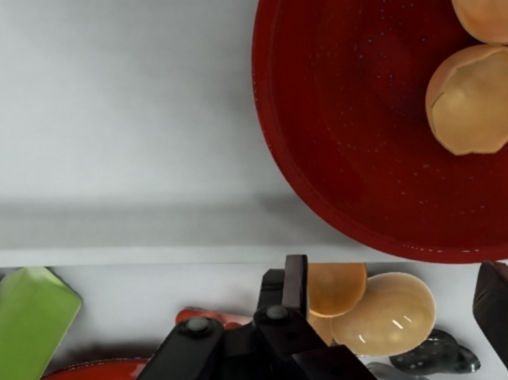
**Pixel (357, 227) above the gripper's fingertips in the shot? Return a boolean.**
True.

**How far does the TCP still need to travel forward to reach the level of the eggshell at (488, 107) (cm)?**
Still 6.5 cm.

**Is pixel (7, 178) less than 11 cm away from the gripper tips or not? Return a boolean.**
false

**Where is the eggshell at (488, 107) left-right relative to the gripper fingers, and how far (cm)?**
Should be 5.1 cm right.

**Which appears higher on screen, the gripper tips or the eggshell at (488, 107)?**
The eggshell at (488, 107) is higher in the image.

